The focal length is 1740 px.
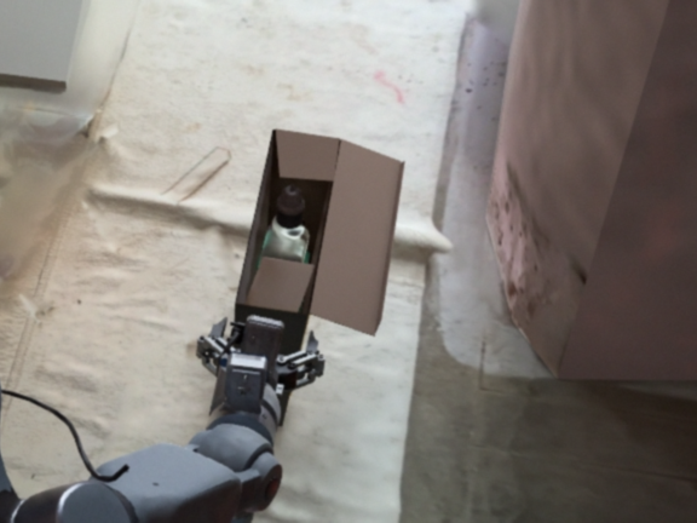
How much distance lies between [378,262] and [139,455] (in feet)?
1.733

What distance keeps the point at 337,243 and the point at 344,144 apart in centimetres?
16.0

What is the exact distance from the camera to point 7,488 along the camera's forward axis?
4.821 ft

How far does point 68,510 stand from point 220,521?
284 millimetres

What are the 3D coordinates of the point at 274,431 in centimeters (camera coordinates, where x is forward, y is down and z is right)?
(186.2, 18.2, -8.0)

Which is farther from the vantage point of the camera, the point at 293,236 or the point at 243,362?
the point at 293,236

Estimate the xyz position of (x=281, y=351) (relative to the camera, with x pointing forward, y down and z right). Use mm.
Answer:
(2087, 108, -81)

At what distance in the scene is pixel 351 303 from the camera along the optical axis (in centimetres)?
205.6

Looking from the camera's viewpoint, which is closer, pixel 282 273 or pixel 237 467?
pixel 237 467

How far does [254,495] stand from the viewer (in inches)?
69.72

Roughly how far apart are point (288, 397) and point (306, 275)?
0.184 metres

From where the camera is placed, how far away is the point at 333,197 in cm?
213.9

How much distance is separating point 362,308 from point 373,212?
14.9 cm

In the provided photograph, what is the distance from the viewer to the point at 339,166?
85.55 inches

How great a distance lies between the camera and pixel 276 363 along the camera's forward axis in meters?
1.972

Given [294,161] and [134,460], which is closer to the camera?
[134,460]

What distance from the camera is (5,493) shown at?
146.3cm

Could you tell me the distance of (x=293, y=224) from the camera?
7.194ft

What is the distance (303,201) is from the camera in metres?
2.190

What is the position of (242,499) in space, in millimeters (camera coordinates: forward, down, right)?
(1744, 238, -106)

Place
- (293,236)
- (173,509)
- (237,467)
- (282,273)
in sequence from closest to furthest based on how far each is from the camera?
(173,509)
(237,467)
(282,273)
(293,236)

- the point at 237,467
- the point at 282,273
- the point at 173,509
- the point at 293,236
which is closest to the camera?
the point at 173,509

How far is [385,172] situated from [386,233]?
96 millimetres
